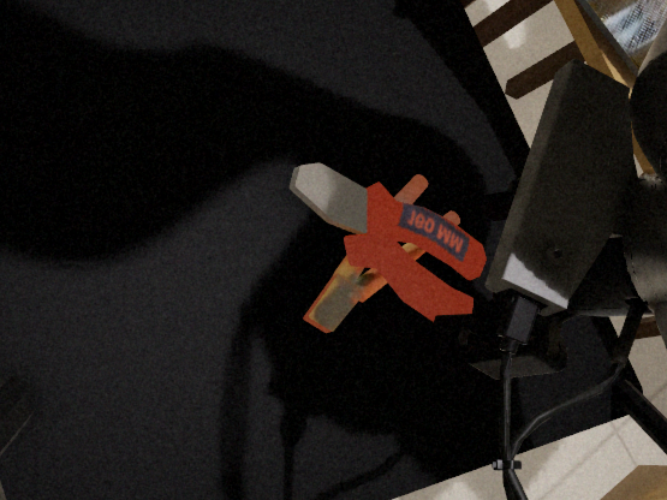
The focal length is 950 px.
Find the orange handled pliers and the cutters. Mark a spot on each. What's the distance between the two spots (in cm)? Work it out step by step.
Orange handled pliers: pixel (373, 203), depth ≈ 64.4 cm
Cutters: pixel (333, 314), depth ≈ 62.3 cm
Difference across the image ≈ 7.7 cm
Depth difference = 64.4 - 62.3 = 2.1 cm
Distance = sqrt(difference across the image^2 + depth difference^2) = sqrt(7.7^2 + 2.1^2) = 8.0 cm
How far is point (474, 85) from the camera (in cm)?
73.6
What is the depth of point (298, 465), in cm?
59.8
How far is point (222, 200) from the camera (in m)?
0.621
